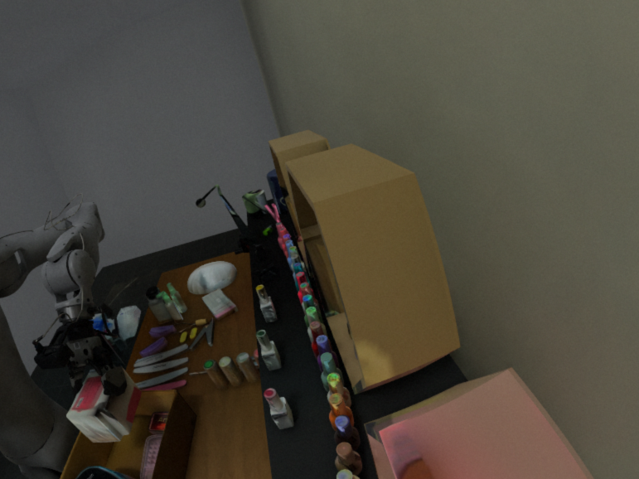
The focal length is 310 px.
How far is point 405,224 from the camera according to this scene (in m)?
0.266

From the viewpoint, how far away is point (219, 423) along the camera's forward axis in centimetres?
55.4

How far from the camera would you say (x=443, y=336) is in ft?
0.870

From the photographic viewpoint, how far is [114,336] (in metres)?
0.451

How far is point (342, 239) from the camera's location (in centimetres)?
25.9

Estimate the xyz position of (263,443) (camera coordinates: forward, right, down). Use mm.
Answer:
(503, -95, 404)

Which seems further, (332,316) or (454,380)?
(332,316)

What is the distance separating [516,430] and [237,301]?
883 mm

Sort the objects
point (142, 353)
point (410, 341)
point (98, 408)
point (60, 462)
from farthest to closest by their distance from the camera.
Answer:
point (142, 353)
point (60, 462)
point (98, 408)
point (410, 341)

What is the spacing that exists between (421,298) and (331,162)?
0.186 m

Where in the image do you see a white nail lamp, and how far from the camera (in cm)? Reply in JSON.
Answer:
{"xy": [208, 272], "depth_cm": 102.2}

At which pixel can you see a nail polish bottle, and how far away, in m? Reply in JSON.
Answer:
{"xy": [344, 434], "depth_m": 0.302}

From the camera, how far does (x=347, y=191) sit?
0.869 feet

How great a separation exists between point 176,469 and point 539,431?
0.584 meters

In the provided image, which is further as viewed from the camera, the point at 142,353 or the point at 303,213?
the point at 142,353

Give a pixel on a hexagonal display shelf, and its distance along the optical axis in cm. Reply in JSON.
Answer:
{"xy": [457, 454], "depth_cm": 14.6}

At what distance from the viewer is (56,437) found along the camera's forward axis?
421 mm

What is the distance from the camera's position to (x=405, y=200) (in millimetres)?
267

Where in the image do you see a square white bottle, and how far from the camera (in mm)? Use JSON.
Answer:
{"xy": [268, 355], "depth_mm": 448}

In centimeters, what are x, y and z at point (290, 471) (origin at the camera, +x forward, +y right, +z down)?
(31.1, -2.6, 29.4)

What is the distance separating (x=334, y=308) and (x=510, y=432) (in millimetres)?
411
